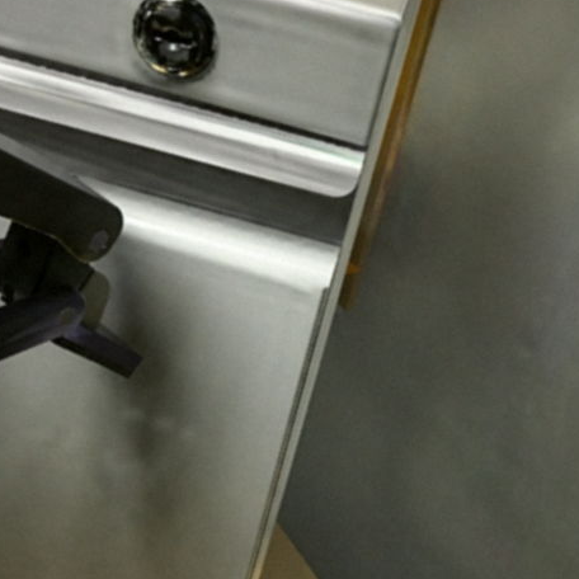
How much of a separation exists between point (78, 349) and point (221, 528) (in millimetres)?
102

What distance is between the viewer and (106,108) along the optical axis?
223 mm

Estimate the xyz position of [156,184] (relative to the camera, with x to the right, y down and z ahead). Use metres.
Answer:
(-0.035, -0.028, 0.249)

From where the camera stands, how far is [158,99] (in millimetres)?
221

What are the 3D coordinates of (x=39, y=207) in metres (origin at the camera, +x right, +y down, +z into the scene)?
(-0.049, -0.016, 0.186)

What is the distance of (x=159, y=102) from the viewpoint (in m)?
0.22

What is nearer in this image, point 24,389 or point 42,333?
point 42,333

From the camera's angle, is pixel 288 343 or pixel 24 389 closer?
pixel 288 343

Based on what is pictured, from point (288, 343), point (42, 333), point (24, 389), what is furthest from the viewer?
point (24, 389)

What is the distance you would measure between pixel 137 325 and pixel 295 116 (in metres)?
0.08

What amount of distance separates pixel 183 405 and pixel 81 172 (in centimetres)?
7.2

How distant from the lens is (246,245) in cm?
23.9

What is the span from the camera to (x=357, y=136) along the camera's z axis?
0.708ft

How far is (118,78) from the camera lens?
22.0 cm

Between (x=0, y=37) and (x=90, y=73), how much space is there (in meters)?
0.02

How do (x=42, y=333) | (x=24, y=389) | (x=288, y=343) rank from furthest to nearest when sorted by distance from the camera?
(x=24, y=389), (x=288, y=343), (x=42, y=333)

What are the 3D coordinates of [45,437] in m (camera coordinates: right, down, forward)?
(-0.077, 0.046, 0.292)

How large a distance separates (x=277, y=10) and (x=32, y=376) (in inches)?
5.31

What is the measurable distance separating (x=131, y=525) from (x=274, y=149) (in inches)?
5.87

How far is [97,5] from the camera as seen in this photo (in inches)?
8.29

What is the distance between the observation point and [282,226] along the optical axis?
0.816 ft

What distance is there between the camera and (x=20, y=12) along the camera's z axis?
0.21 m
